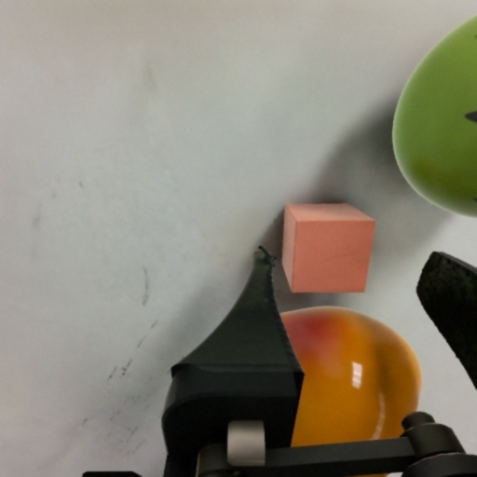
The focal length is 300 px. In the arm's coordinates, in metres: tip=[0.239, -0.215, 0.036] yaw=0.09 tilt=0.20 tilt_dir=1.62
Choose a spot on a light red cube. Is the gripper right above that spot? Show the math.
Light red cube: pixel (319, 232)
Where the gripper would land: (336, 258)
Error right in the image ≈ -0.009 m
Error up in the image ≈ 0.013 m
Image right, in the arm's axes = (cos(yaw), sin(yaw)) = (cos(0.09), sin(0.09)) = (0.996, 0.090)
Image up, in the arm's axes = (-sin(yaw), cos(yaw)) = (-0.090, 0.996)
Move = error right × image right + error up × image up = -0.009 × (0.996, 0.090) + 0.013 × (-0.090, 0.996) = (-0.010, 0.012) m
New position = tip + move = (0.239, -0.215) + (-0.010, 0.012) = (0.229, -0.203) m
Distance to move = √((-0.010)² + 0.012²) = 0.016 m
Lined up (within 0.02 m)? 0.016 < 0.02, so yes
